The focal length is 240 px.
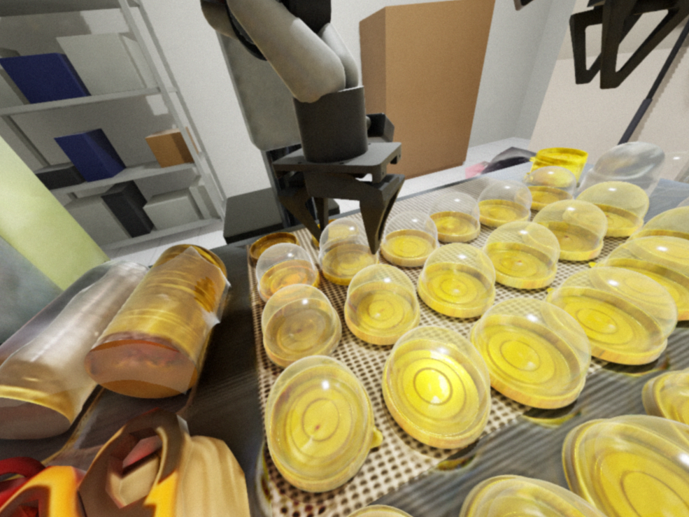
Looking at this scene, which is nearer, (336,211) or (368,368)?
(368,368)

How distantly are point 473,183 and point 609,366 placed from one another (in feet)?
1.128

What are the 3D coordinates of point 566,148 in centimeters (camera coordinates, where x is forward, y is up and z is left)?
(40.7, 18.6, -37.2)

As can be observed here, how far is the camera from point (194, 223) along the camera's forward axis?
1831 millimetres

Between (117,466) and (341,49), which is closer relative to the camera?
(117,466)

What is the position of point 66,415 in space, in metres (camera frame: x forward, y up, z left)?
(0.159, -0.105, 0.188)

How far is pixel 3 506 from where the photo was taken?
4.51 inches

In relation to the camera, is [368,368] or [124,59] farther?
[124,59]

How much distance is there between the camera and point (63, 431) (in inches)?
6.63

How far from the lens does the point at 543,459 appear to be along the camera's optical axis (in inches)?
5.32

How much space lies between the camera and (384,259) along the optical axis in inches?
11.47

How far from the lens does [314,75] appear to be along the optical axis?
15.5 centimetres

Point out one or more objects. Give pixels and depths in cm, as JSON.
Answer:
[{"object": "clear dome", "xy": [321, 429], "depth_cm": 11.9}]

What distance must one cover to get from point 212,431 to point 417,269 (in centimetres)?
22.9

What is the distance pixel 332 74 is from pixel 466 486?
25.7 cm

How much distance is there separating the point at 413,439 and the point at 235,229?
93.2 centimetres

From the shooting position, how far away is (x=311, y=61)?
0.151m

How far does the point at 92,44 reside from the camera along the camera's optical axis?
1205mm
